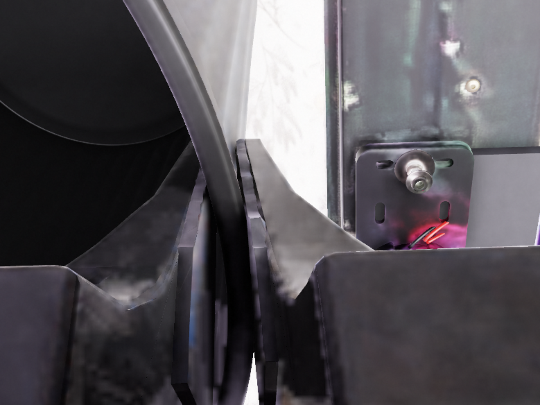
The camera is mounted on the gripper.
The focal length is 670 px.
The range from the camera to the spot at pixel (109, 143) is 408 mm.
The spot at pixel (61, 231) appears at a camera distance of 330 mm.
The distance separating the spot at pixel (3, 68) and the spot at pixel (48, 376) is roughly 391 mm.
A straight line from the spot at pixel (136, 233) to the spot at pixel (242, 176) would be 32 mm long.
